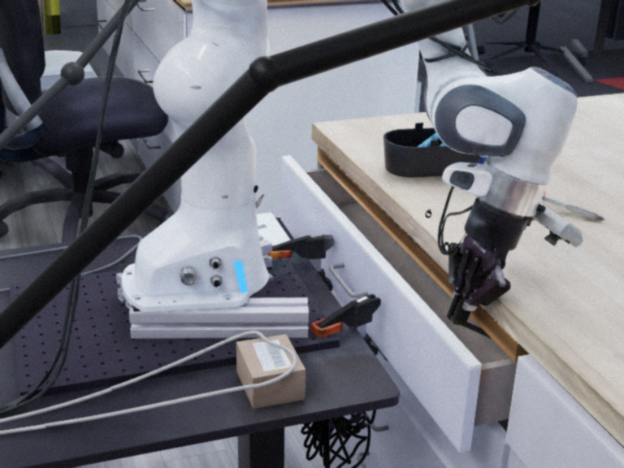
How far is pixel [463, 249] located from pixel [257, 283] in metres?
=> 0.32
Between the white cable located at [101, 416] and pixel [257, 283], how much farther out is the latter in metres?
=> 0.21
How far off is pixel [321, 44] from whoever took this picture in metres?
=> 0.83
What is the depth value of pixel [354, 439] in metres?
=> 1.91
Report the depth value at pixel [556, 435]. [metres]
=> 1.19
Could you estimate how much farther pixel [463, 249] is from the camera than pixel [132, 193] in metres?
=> 0.43
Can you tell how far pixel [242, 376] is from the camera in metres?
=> 1.32
